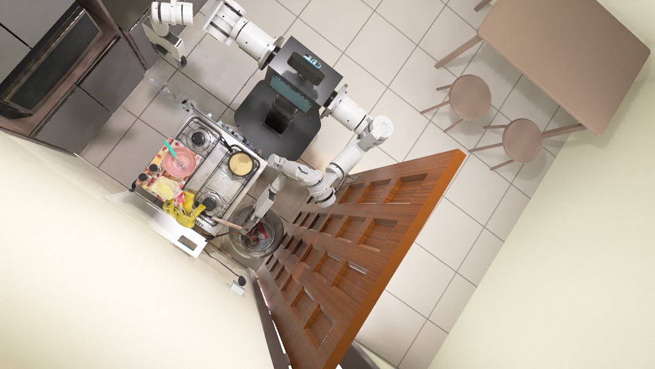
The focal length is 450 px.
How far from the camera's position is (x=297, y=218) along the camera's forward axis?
10.151 ft

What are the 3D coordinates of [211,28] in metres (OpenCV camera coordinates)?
(-0.492, -0.660, 1.890)

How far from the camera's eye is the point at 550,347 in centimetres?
255.3

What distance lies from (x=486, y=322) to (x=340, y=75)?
7.179 ft

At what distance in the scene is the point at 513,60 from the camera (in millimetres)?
2833

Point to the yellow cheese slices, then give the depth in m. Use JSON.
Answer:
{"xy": [163, 186], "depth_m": 2.257}

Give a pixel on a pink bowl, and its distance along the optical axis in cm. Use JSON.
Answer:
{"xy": [173, 165], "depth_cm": 228.8}

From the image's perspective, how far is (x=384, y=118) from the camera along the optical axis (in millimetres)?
1984

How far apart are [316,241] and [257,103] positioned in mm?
1266

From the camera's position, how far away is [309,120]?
3037 mm

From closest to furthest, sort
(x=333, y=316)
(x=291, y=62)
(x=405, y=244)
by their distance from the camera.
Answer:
(x=405, y=244) < (x=333, y=316) < (x=291, y=62)

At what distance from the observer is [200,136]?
7.708ft

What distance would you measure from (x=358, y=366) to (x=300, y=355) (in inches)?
62.69

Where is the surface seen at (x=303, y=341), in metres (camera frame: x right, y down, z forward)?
(-0.075, 0.489, 1.393)

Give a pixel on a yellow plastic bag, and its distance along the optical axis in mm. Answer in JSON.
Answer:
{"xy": [183, 219], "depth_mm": 2205}

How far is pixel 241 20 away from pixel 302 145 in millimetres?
1216

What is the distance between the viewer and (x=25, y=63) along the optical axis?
6.126 ft

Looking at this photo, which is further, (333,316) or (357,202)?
(357,202)

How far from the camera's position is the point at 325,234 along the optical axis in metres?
2.062

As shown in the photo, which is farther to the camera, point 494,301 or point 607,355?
point 494,301

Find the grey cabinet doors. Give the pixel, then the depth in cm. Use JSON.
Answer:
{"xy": [80, 112], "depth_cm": 244.5}
